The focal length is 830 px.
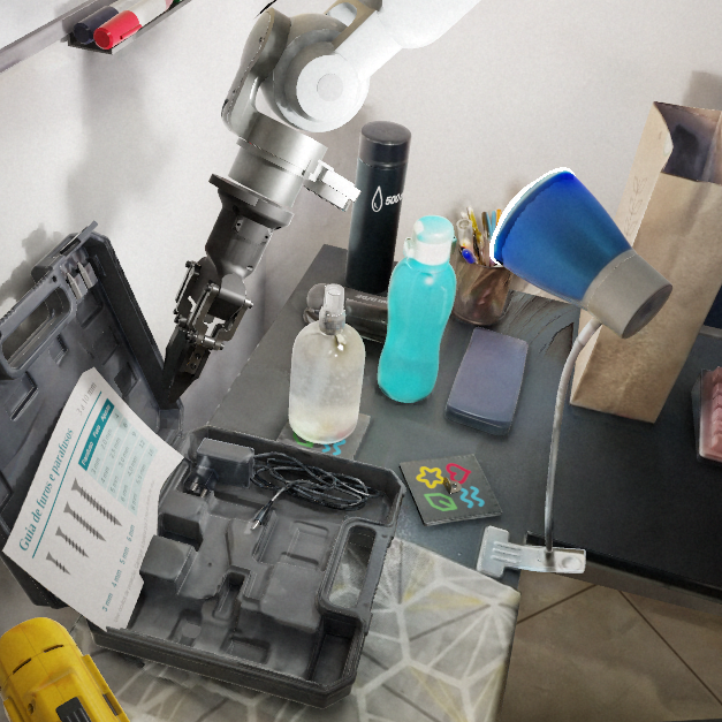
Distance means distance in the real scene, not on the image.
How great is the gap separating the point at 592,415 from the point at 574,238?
1.342ft

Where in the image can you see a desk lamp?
(583, 260)

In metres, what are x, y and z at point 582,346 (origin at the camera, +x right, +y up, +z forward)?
(0.175, 0.012, 0.659)

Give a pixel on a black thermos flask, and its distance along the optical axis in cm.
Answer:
(373, 184), 103.5 cm

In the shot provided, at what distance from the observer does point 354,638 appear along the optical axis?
27.17 inches

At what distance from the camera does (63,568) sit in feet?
2.114

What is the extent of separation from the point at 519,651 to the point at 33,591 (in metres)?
1.145

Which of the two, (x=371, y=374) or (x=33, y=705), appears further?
(x=371, y=374)

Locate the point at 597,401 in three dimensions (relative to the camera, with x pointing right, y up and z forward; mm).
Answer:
(279, -48, 983)

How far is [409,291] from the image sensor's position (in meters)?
0.872

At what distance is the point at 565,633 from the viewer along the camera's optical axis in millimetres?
1614

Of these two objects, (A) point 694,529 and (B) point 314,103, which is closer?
(B) point 314,103

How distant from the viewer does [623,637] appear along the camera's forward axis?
1621 millimetres

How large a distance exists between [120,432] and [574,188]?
0.448 metres

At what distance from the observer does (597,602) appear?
1679mm

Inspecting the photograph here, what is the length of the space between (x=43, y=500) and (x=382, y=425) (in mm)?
399

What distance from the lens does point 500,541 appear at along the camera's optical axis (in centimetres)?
81.6

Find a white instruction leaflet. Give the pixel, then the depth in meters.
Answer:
[105,506], 0.712 meters

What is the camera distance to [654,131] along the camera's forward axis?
92.9cm

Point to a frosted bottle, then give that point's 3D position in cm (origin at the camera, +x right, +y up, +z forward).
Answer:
(327,415), at (-3.5, -5.6, 86.4)

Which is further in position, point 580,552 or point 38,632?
point 580,552
